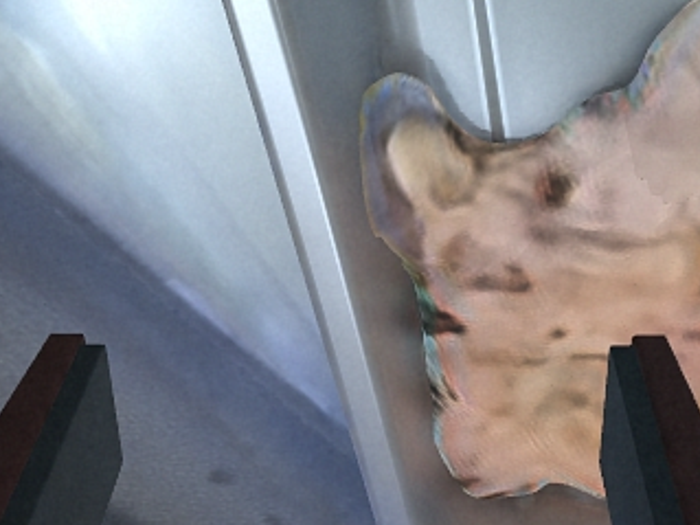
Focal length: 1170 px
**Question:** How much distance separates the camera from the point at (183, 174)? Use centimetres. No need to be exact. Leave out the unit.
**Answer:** 32

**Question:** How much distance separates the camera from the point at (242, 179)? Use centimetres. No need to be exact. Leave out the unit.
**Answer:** 32

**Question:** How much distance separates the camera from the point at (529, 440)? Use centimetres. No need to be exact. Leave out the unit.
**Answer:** 35

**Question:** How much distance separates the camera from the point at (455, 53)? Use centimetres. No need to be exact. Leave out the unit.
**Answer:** 29

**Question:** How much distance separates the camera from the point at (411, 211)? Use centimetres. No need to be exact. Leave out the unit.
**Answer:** 30

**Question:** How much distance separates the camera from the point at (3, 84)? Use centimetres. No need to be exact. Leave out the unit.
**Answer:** 30

